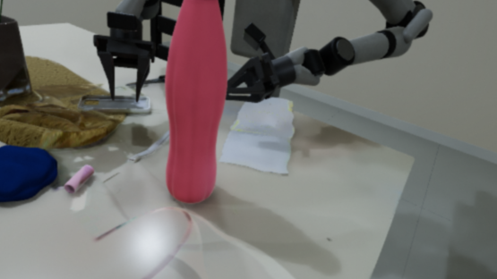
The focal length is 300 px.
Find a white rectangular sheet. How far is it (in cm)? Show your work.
Position in the image: (258, 122)
Endpoints: (231, 129), (291, 137)
Apparent size = √((291 - 231)² + (137 - 129)²) = 61 px
True size ≈ 13.4 cm
Depth = focal length × true size / apparent size = 300 × 13.4 / 61 = 65.9 cm
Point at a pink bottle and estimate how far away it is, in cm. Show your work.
Position in the image: (198, 73)
Endpoints: (165, 98), (225, 98)
Apparent size = 225 - 165 = 60 px
True size ≈ 7.3 cm
Depth = focal length × true size / apparent size = 300 × 7.3 / 60 = 36.5 cm
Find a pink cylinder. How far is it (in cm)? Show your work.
Position in the image: (86, 173)
Endpoints: (67, 191), (91, 167)
Apparent size = √((91 - 67)² + (191 - 167)²) = 34 px
True size ≈ 4.9 cm
Depth = focal length × true size / apparent size = 300 × 4.9 / 34 = 43.2 cm
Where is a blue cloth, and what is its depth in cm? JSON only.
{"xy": [7, 173], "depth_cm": 41.9}
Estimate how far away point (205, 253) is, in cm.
38.4
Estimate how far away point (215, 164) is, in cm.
44.0
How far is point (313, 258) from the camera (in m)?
0.40
